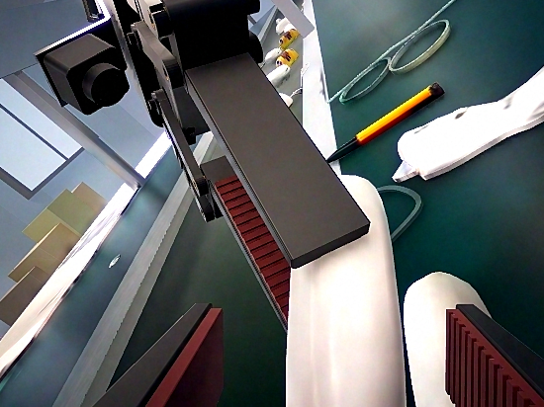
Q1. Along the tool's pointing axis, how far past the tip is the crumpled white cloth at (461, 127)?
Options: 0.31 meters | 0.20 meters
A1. 0.20 meters

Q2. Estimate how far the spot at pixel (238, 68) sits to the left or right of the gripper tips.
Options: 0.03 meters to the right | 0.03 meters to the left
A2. 0.03 meters to the left

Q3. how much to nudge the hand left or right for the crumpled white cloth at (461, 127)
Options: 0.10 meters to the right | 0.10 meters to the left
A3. 0.10 meters to the right

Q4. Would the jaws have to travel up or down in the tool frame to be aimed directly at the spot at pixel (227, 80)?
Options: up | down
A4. up

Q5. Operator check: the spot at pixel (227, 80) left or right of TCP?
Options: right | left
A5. left

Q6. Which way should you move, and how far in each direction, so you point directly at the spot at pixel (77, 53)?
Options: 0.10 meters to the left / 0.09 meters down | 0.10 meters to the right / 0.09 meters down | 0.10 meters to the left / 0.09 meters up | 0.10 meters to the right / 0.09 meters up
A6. 0.10 meters to the left / 0.09 meters up

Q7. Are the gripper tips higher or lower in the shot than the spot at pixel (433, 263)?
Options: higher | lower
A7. lower

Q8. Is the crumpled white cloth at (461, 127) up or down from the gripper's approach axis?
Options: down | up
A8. up

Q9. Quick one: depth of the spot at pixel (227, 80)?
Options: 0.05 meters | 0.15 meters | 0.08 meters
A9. 0.15 meters

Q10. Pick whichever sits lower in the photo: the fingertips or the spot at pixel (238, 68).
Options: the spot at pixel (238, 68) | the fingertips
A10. the fingertips

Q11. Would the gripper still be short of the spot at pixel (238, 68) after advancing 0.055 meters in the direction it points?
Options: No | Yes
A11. No

